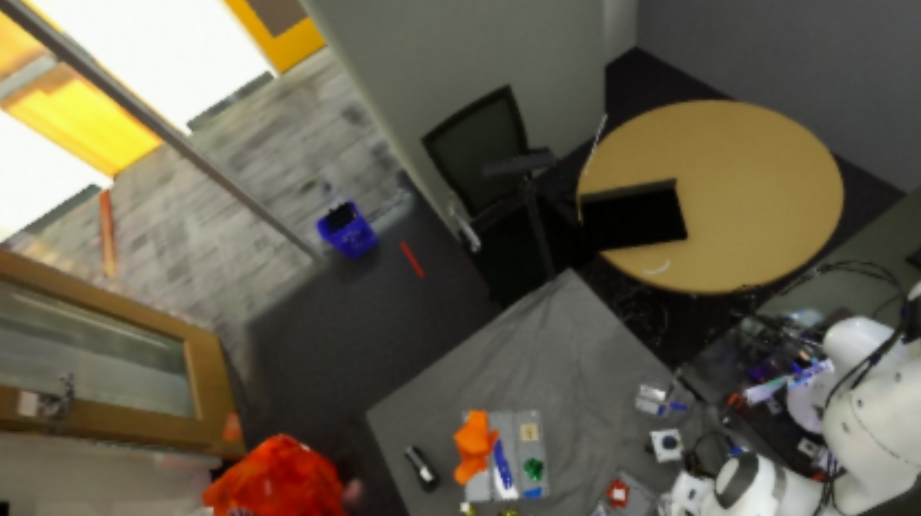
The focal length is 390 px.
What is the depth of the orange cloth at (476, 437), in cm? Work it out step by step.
Actual size: about 17.2 cm
Edge pixels: (476, 412), (476, 473)
Apparent size = 473 - 412 = 61 px
Depth = focal length * actual size / apparent size = 390 * 17.2 / 61 = 110.0 cm
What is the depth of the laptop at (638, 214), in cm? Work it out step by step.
Actual size: about 35.5 cm
Edge pixels: (583, 224), (680, 208)
Apparent size = sqrt((680 - 583)^2 + (224 - 208)^2) = 98 px
Depth = focal length * actual size / apparent size = 390 * 35.5 / 98 = 141.3 cm
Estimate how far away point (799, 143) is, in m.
1.46
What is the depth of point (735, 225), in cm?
138.1
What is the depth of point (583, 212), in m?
1.53
